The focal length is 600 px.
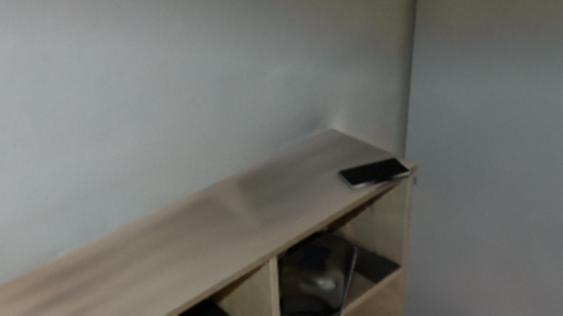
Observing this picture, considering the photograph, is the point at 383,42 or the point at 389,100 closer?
the point at 383,42

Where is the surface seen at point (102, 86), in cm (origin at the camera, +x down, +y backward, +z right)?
(-12.5, -105.2, -31.1)

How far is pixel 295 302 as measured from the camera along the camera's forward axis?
1.20m

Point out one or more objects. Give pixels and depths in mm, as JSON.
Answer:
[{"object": "phone", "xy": [361, 172], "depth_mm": 1264}]

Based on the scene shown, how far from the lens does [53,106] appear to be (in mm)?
1004

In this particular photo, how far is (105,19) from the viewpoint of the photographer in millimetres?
1011

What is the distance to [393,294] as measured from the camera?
1.49 metres

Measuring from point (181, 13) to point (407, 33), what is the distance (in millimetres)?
714

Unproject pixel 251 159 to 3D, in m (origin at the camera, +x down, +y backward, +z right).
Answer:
(0.004, -1.366, -0.068)

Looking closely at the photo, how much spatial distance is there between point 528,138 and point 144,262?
96.9 cm

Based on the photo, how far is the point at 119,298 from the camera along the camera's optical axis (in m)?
0.97

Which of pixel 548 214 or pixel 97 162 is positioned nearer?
pixel 97 162

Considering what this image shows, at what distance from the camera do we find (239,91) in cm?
127.0

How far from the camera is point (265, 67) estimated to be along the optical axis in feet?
4.25

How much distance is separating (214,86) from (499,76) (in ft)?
2.34

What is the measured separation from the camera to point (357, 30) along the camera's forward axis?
145.9 centimetres

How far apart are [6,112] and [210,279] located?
0.42 metres

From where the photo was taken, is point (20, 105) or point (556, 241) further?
point (556, 241)
